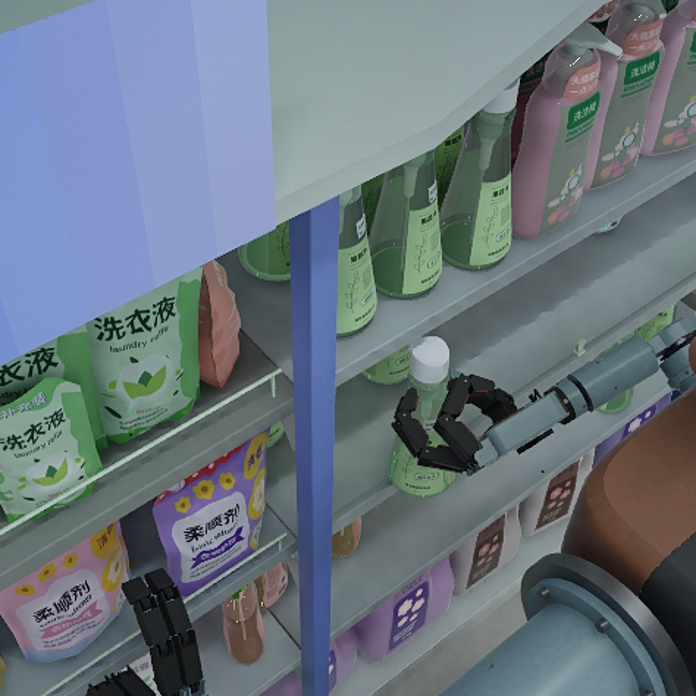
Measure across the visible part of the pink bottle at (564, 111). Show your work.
True size ≈ 24.3 cm
Opposite edges: (530, 237), (589, 23)
Size in pixels = √((589 − 530)² + (237 − 23)²) = 222 px
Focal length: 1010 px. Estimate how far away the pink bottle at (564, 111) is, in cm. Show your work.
Distance = focal length × true size ÷ size in pixels = 1010 × 24.3 ÷ 222 = 110.6 cm
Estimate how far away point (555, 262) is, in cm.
156.7
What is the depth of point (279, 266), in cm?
107.6
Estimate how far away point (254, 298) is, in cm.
108.1
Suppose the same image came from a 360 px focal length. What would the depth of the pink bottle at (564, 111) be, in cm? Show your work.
Distance = focal length × true size ÷ size in pixels = 360 × 24.3 ÷ 222 = 39.4 cm
